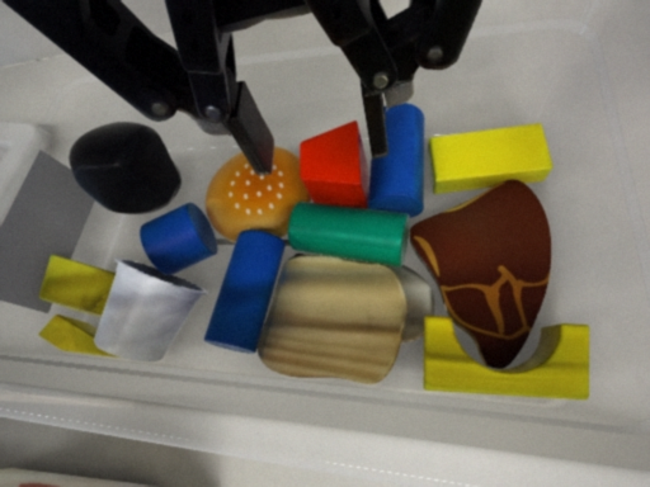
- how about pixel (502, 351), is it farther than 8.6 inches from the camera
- Nope.
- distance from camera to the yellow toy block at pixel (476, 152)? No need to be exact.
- 8 inches.
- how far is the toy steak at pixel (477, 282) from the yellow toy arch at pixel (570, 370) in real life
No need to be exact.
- 2 inches.
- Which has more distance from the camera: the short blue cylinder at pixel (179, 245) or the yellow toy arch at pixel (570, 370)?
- The short blue cylinder.
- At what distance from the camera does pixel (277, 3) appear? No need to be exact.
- 4 inches.
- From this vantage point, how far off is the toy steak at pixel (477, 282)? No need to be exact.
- 7 inches.
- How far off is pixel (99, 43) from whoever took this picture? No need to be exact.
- 5 inches.
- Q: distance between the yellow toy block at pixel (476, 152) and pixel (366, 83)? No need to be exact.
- 4 inches.
